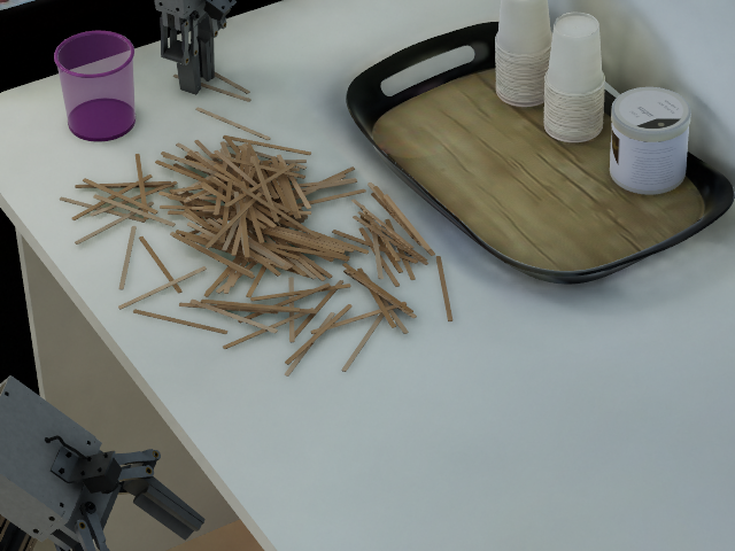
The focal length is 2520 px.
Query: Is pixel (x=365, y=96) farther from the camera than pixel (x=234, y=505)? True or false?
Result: True.
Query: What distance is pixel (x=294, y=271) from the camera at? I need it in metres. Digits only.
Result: 2.71
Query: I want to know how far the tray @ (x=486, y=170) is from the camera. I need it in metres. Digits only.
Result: 2.84
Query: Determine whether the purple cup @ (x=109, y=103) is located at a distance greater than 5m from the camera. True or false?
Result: False.
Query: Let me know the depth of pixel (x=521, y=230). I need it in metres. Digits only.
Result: 2.75
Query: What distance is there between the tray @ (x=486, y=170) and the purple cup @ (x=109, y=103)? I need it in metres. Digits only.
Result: 0.43
